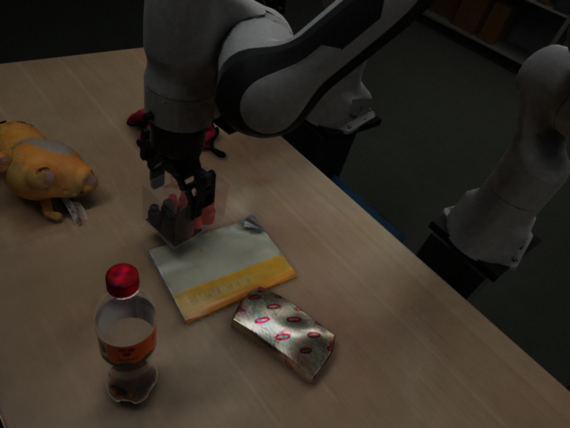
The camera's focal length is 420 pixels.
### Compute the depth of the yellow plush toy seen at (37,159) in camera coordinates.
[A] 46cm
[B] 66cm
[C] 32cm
B

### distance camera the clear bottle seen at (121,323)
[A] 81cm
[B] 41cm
B

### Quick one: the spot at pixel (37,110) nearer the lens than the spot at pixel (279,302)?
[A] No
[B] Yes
A

